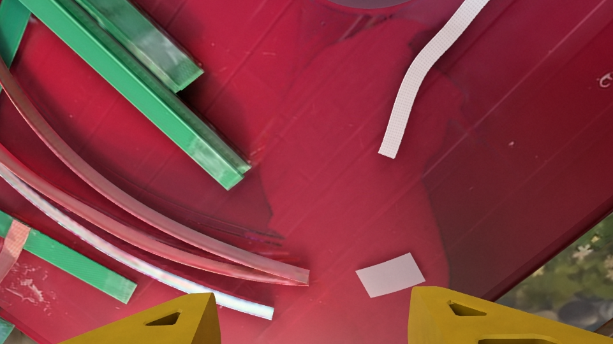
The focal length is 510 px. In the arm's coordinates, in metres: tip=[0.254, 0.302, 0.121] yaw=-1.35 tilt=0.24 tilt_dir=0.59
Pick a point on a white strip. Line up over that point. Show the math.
White strip: pixel (443, 40)
Where the gripper would land: (333, 112)
Offset right in the image ≈ 0.052 m
Offset up in the image ≈ 0.034 m
Image right, in the arm's axes = (cos(yaw), sin(yaw)) = (cos(-1.35), sin(-1.35)) = (0.219, -0.976)
Image up, in the arm's axes = (-sin(yaw), cos(yaw)) = (0.976, 0.219)
Move = offset right × image right + offset up × image up = 0.052 × (0.219, -0.976) + 0.034 × (0.976, 0.219) = (0.045, -0.043) m
Goal = tip + move = (0.254, 0.302) + (0.045, -0.043) = (0.299, 0.259) m
Distance to move = √(0.045² + (-0.043)²) = 0.062 m
Already lined up (within 0.02 m)? 0.062 ≥ 0.02, so no
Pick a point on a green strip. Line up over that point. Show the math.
Green strip: pixel (161, 111)
Where the gripper would land: (333, 112)
Offset right in the image ≈ -0.086 m
Offset up in the image ≈ 0.004 m
Image right, in the arm's axes = (cos(yaw), sin(yaw)) = (cos(-1.35), sin(-1.35)) = (0.219, -0.976)
Image up, in the arm's axes = (-sin(yaw), cos(yaw)) = (0.976, 0.219)
Move = offset right × image right + offset up × image up = -0.086 × (0.219, -0.976) + 0.004 × (0.976, 0.219) = (-0.015, 0.085) m
Goal = tip + move = (0.254, 0.302) + (-0.015, 0.085) = (0.239, 0.387) m
Distance to move = √((-0.015)² + 0.085²) = 0.086 m
Already lined up (within 0.02 m)? 0.086 ≥ 0.02, so no
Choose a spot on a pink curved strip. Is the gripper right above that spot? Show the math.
Pink curved strip: pixel (263, 262)
Where the gripper would land: (333, 112)
Offset right in the image ≈ -0.039 m
Offset up in the image ≈ -0.083 m
Image right, in the arm's axes = (cos(yaw), sin(yaw)) = (cos(-1.35), sin(-1.35)) = (0.219, -0.976)
Image up, in the arm's axes = (-sin(yaw), cos(yaw)) = (0.976, 0.219)
Move = offset right × image right + offset up × image up = -0.039 × (0.219, -0.976) + (-0.083) × (0.976, 0.219) = (-0.090, 0.020) m
Goal = tip + move = (0.254, 0.302) + (-0.090, 0.020) = (0.164, 0.322) m
Distance to move = √((-0.090)² + 0.020²) = 0.092 m
Lined up (within 0.02 m)? 0.092 ≥ 0.02, so no
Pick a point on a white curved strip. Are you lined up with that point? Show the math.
White curved strip: pixel (46, 207)
Where the gripper would land: (333, 112)
Offset right in the image ≈ -0.160 m
Offset up in the image ≈ -0.049 m
Image right, in the arm's axes = (cos(yaw), sin(yaw)) = (cos(-1.35), sin(-1.35)) = (0.219, -0.976)
Image up, in the arm's axes = (-sin(yaw), cos(yaw)) = (0.976, 0.219)
Move = offset right × image right + offset up × image up = -0.160 × (0.219, -0.976) + (-0.049) × (0.976, 0.219) = (-0.083, 0.145) m
Goal = tip + move = (0.254, 0.302) + (-0.083, 0.145) = (0.171, 0.447) m
Distance to move = √((-0.083)² + 0.145²) = 0.167 m
Lined up (within 0.02 m)? 0.167 ≥ 0.02, so no
